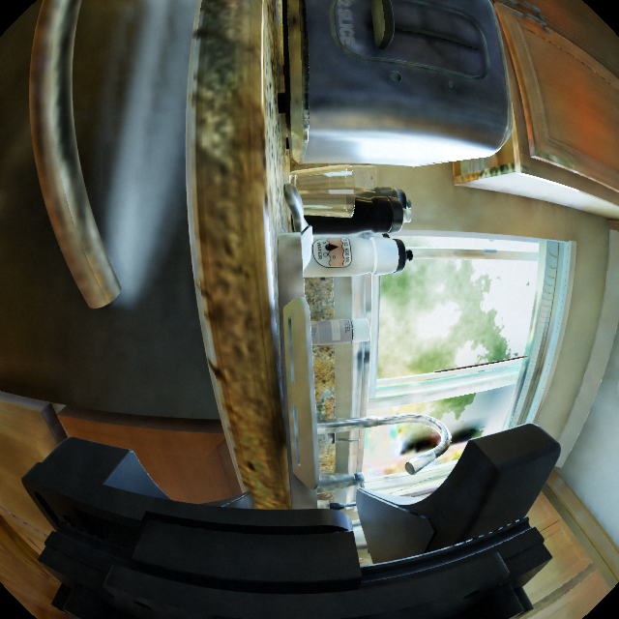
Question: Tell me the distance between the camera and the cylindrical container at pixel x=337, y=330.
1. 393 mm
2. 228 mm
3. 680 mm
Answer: 3.

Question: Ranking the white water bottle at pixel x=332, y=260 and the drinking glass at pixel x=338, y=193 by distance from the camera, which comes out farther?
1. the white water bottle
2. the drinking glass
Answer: 1.

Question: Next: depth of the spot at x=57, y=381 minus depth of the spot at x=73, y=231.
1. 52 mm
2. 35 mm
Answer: 1.

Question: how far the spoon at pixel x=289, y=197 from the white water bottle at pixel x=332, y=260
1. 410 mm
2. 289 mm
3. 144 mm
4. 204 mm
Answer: 2.

